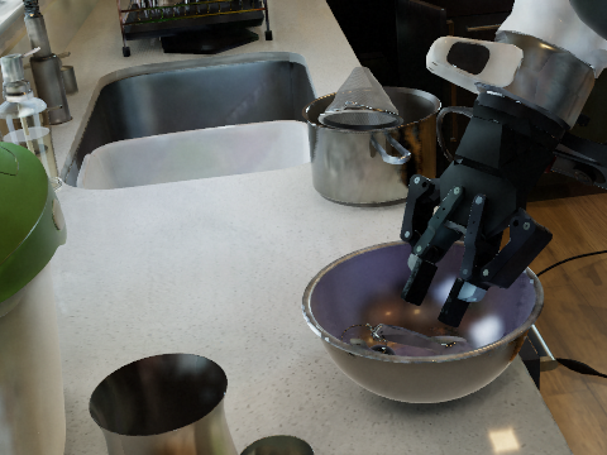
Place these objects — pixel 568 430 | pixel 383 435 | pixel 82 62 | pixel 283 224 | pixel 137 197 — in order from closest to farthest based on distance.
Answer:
pixel 383 435
pixel 283 224
pixel 137 197
pixel 82 62
pixel 568 430

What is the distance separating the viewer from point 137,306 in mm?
906

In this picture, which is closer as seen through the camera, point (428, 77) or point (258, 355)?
point (258, 355)

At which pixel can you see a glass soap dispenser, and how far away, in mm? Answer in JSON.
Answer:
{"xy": [23, 121], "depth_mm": 1143}

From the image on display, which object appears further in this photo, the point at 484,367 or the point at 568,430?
the point at 568,430

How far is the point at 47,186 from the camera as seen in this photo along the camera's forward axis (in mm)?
639

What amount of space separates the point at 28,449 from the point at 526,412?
0.373m

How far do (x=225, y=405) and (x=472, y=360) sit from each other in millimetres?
218

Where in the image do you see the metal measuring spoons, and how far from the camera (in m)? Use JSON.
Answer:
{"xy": [454, 344], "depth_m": 0.734}

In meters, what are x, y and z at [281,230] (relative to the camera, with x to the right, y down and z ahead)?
(-0.026, 0.004, 1.036)

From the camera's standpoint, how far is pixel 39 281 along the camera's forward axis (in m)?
0.604

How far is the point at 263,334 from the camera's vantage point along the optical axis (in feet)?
2.733

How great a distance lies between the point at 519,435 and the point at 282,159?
0.935 meters

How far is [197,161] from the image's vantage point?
4.992ft

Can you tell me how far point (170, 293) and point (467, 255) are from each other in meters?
0.365

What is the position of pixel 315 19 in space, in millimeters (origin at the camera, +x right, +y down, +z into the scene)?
(28, -490, 2063)

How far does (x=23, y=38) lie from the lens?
166.1cm

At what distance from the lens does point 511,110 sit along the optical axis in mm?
663

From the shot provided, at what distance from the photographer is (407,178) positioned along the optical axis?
3.460ft
